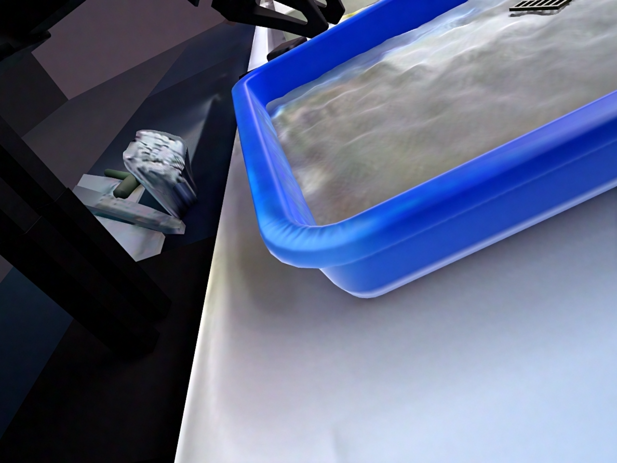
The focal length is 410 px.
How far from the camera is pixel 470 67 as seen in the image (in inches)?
7.18

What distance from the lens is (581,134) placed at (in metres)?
0.087

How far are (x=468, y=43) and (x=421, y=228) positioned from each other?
155mm

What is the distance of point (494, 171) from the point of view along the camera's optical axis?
0.089m

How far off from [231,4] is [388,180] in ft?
0.790

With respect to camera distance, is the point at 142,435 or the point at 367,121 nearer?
the point at 367,121

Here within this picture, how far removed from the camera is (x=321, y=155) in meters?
0.177

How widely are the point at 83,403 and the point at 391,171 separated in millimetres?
929

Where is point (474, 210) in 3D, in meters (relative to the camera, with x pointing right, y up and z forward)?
(0.042, 0.005, 0.103)

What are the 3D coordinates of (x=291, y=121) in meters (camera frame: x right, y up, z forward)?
(-0.009, 0.060, 0.222)

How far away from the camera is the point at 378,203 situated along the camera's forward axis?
0.441ft

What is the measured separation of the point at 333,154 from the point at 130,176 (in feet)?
8.243

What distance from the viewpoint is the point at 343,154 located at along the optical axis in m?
0.168

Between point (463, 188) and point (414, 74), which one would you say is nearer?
point (463, 188)

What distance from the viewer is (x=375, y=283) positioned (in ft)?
0.374

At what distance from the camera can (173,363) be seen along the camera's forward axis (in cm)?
81.9
